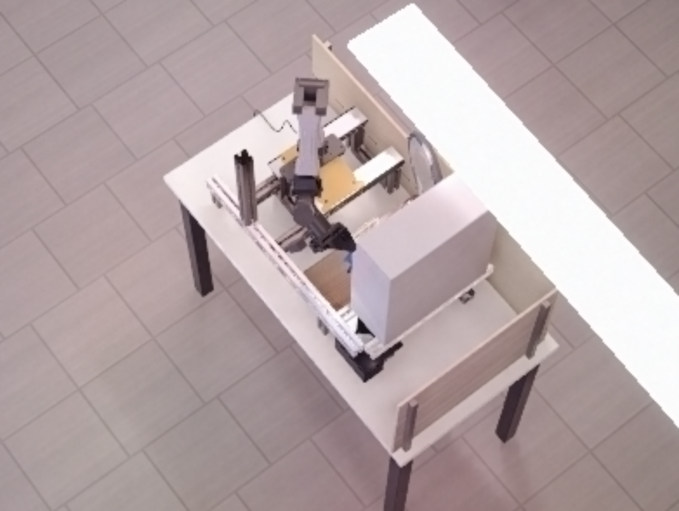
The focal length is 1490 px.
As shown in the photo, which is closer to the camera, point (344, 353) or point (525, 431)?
point (344, 353)

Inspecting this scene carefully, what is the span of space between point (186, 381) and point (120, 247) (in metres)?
0.564

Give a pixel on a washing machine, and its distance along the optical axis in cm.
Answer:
(396, 298), 388.5 cm

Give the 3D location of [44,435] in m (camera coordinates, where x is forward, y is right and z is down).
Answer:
(4.964, -0.980, 0.597)

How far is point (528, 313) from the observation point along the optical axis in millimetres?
3939

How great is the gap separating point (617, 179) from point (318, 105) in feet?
6.043

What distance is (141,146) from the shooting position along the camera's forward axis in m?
5.456

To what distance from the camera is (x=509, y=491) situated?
4898 millimetres

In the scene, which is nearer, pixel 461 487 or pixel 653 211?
pixel 461 487

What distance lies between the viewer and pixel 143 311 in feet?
16.948

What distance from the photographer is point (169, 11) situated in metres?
5.720

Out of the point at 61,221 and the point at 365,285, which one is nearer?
the point at 365,285

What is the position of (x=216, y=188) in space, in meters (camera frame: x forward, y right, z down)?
(4.354, -0.359, -0.195)

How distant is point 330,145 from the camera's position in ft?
14.232

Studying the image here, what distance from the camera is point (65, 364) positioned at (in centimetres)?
507.7

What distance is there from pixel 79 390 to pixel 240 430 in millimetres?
565

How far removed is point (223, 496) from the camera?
4.879 meters

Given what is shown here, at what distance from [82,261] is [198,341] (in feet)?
1.696
